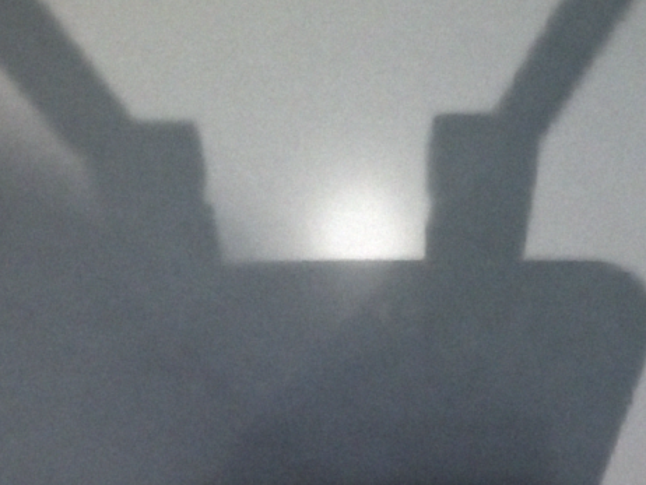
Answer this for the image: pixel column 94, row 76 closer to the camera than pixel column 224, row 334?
Yes
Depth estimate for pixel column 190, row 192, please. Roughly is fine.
Around 9 cm.
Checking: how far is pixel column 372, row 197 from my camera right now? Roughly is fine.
9 cm from the camera.
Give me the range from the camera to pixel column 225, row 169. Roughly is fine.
Roughly 9 cm.
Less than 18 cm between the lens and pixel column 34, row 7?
Yes
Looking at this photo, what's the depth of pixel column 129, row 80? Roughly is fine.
Close to 8 cm.
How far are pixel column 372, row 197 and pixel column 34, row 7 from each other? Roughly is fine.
Around 5 cm.
